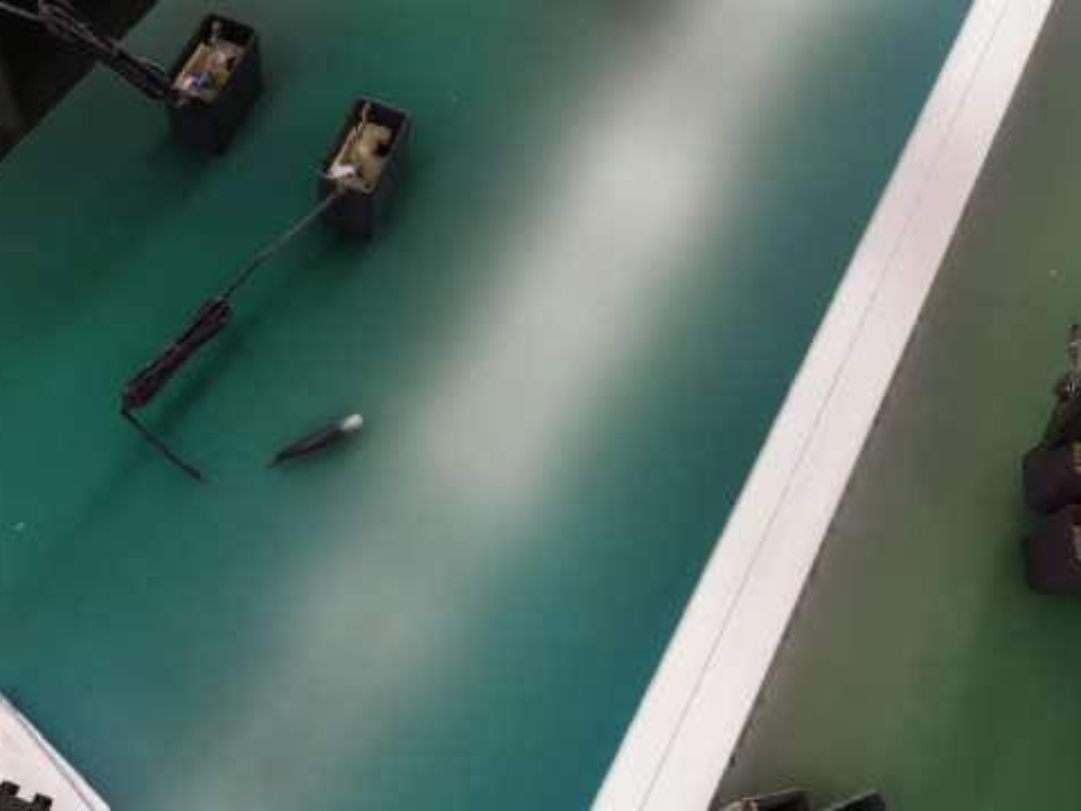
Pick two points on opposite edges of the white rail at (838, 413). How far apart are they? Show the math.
True span ≈ 3.9 cm
Edges: (788, 390), (871, 429)
Span in the image = sqrt((871 - 788)^2 + (429 - 390)^2) = 92 px
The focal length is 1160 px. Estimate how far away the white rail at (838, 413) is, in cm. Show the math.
Distance from the camera = focal length * true span / span in the image = 1160 * 3.9 / 92 = 49.2 cm
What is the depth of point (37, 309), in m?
0.505
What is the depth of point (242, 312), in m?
0.516
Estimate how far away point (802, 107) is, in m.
0.610
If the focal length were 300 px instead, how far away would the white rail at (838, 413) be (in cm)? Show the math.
Distance from the camera = focal length * true span / span in the image = 300 * 3.9 / 92 = 12.7 cm
